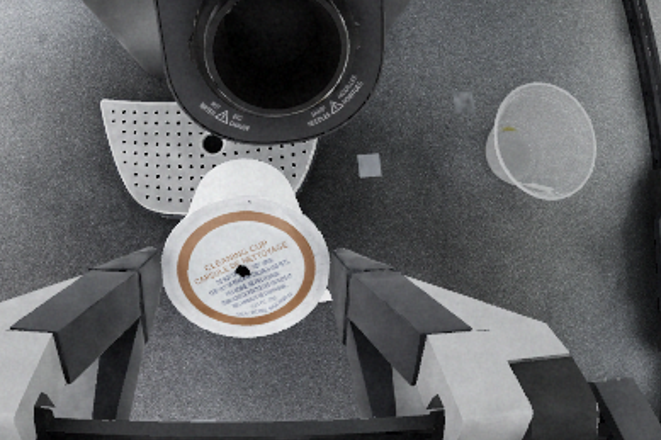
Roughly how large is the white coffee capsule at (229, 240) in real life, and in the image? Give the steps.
True size ≈ 5.4 cm
Endpoints: (197, 188), (284, 329)
Apparent size = √((284 − 197)² + (329 − 188)²) = 166 px
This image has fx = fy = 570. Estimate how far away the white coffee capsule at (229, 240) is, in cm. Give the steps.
Distance = focal length × true size ÷ apparent size = 570 × 5.4 ÷ 166 = 18.5 cm
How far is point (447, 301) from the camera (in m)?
0.112
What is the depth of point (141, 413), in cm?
49.0
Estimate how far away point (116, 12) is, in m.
0.332
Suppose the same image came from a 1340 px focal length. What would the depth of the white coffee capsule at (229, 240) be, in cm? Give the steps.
Distance = focal length × true size ÷ apparent size = 1340 × 5.4 ÷ 166 = 43.6 cm
